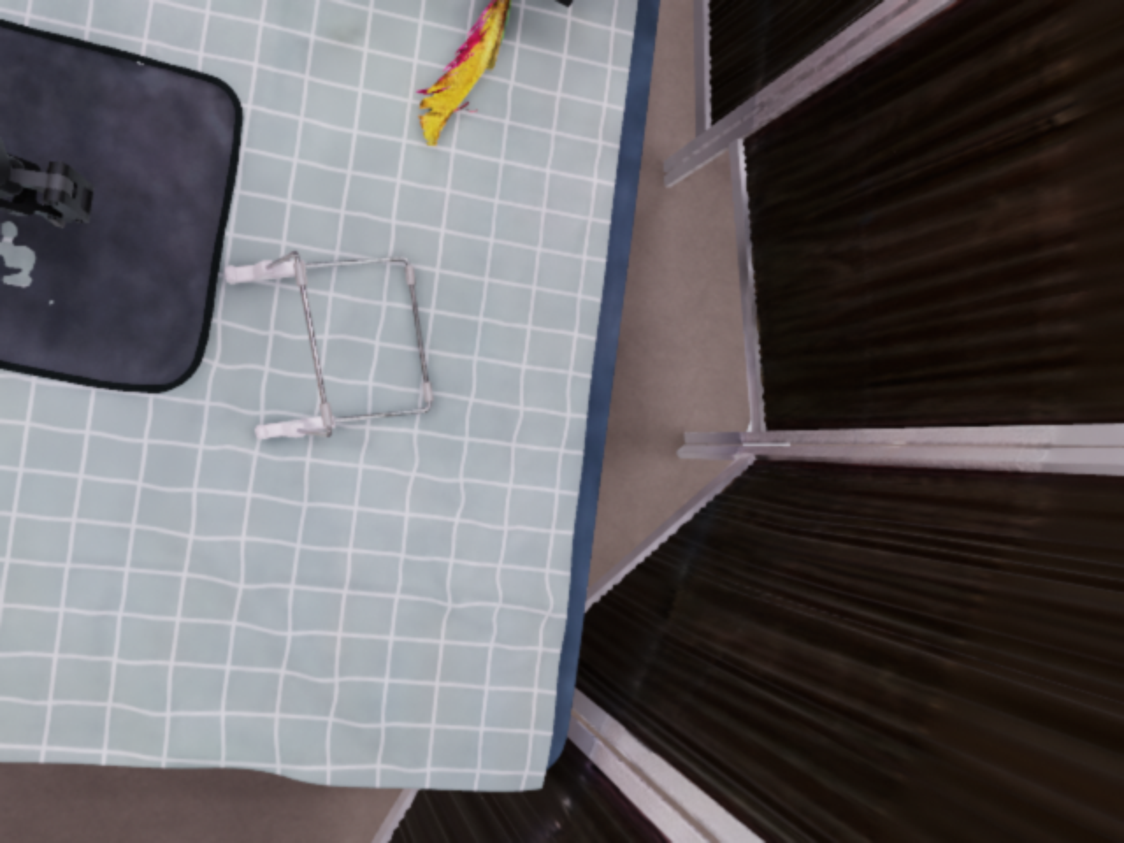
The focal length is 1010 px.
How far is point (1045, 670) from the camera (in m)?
0.747
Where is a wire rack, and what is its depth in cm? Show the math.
Pixel: (288, 267)
Endpoints: (317, 261), (348, 421)
Size in the image = sqrt((348 - 317)**2 + (421 - 261)**2) = 163 px
Real size ~ 14.6 cm
Distance from the camera = focal length * real size / size in the image = 1010 * 14.6 / 163 = 90.5 cm
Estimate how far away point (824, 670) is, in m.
0.950
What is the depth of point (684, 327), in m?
1.813
